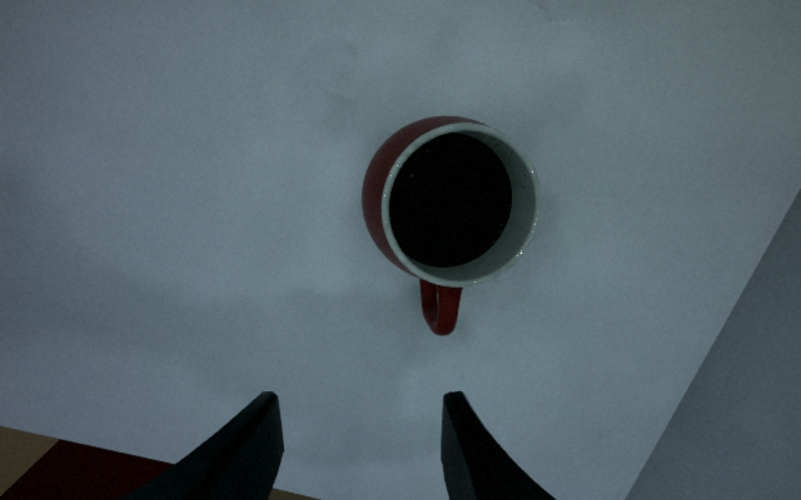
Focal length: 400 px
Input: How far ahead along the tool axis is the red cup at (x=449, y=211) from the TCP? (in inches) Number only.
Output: 4.3
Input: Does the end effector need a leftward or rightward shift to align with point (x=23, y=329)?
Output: left
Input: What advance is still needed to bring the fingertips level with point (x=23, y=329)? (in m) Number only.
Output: 0.125
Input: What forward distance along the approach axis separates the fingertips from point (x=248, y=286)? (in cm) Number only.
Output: 14.4
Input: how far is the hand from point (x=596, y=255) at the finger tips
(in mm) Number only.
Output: 235
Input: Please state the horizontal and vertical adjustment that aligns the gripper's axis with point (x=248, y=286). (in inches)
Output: 3.5 to the left and 0.4 down
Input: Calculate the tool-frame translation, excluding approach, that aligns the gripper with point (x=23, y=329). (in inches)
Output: 9.0 to the left and 1.3 down
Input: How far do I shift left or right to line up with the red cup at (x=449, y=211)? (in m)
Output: 0.039 to the right
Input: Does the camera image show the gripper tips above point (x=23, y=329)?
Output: no
